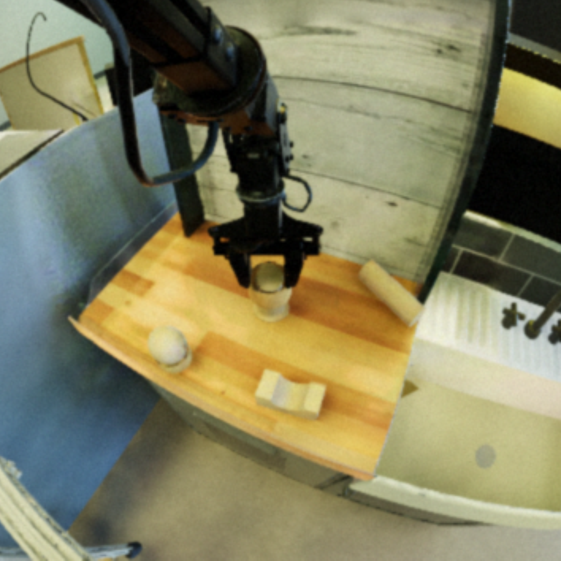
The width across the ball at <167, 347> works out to 1.6 inches.
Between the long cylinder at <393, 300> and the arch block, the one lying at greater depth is the long cylinder.
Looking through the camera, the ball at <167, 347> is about 11.9 inches away.
